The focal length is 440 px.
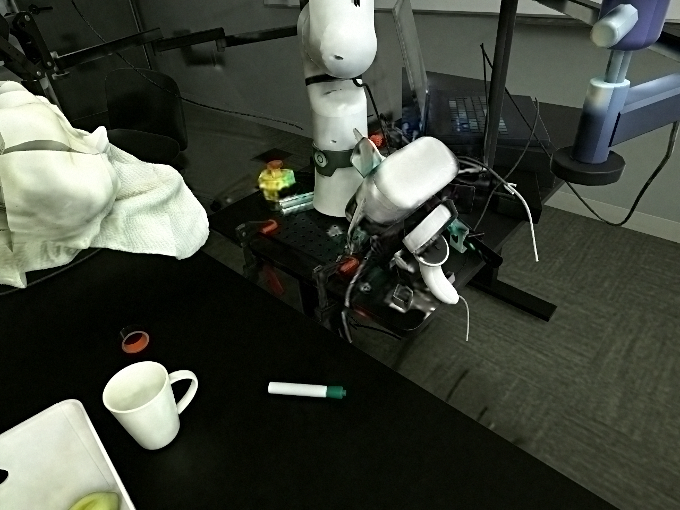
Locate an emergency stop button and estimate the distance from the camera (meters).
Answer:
(278,183), 1.048 meters

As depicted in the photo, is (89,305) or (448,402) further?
(448,402)

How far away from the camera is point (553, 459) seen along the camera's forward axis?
131.0 cm

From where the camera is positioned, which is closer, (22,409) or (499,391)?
(22,409)

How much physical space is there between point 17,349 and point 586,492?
3.078ft

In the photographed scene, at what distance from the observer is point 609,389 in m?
1.492

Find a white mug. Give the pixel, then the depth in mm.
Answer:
[145, 390], 638 mm

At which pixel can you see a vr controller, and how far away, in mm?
[428,247], 703 mm

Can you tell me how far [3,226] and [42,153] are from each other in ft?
0.326

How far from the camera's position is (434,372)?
5.231ft

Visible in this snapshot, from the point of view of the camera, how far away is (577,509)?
528mm

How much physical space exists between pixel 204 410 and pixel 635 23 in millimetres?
679

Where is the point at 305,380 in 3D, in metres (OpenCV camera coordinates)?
(-0.056, 0.202, 0.707)

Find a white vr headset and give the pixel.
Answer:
[407,181]

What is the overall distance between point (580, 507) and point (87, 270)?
39.77 inches

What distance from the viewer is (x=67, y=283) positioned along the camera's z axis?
95.2cm

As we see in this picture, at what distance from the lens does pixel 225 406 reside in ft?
2.218

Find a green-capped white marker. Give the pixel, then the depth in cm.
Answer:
(307, 389), 67.1 cm

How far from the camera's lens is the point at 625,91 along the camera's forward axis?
0.209 m

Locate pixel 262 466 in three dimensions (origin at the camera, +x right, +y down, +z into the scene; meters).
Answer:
(-0.105, 0.287, 0.596)

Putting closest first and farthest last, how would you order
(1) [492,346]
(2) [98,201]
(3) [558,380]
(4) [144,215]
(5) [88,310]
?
(2) [98,201] < (4) [144,215] < (5) [88,310] < (3) [558,380] < (1) [492,346]

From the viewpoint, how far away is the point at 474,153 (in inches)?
41.47
